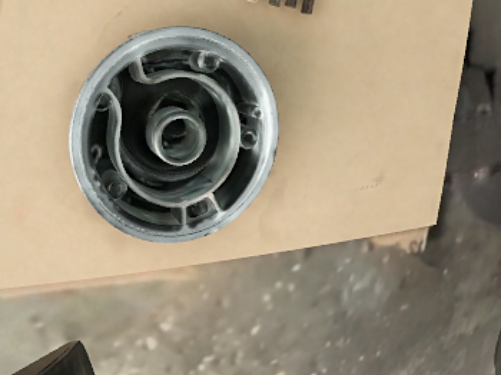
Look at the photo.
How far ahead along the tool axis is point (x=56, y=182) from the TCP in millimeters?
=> ~138 mm
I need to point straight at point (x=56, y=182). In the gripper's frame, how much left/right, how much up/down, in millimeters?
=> left 117 mm and down 11 mm
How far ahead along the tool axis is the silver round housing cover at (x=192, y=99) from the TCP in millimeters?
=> ~168 mm
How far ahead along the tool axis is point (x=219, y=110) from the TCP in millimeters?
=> ~171 mm
